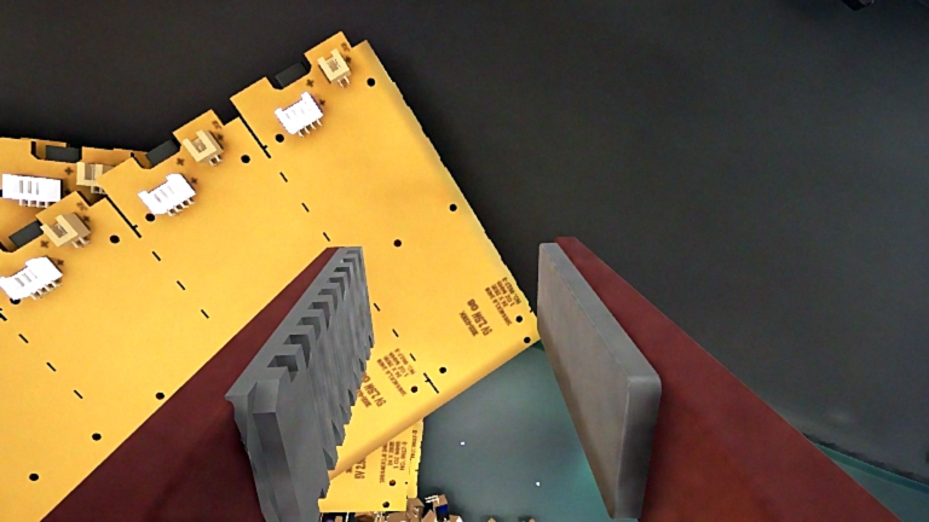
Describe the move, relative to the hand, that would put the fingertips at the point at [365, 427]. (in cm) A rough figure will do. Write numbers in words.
left three centimetres; down six centimetres; forward three centimetres
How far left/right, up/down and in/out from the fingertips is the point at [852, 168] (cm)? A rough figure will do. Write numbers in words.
right seventeen centimetres; up one centimetre; forward ten centimetres
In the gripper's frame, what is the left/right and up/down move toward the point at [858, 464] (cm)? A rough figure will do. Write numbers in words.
right eighteen centimetres; down eleven centimetres
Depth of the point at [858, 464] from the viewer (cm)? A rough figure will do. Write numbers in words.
eighteen centimetres
